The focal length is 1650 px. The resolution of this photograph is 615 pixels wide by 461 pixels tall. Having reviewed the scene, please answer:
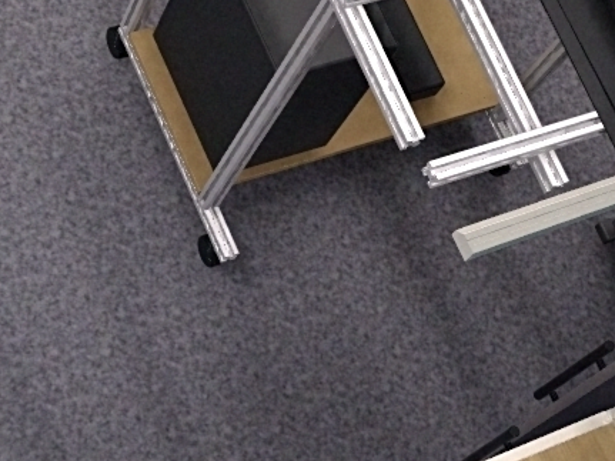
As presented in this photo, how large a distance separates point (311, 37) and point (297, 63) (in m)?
0.050

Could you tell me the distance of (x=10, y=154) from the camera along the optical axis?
204.4cm

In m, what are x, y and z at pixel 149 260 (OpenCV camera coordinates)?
(-0.195, 0.037, 2.047)

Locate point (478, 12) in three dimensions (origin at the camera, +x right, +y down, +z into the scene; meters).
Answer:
(0.169, -0.215, 1.619)

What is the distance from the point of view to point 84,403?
6.397 feet

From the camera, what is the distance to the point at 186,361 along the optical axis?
79.12 inches

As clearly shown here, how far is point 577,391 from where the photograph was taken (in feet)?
5.504

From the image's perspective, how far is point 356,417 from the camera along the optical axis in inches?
80.73

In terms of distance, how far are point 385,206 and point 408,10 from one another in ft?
0.848

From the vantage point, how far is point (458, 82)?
2.190m

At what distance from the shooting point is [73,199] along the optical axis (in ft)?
6.717

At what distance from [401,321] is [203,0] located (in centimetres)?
50.1

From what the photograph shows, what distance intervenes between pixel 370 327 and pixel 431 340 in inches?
3.35

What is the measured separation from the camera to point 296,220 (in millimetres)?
2133

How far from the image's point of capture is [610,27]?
1.630 m

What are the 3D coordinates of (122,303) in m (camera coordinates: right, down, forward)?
(-0.224, 0.089, 2.014)
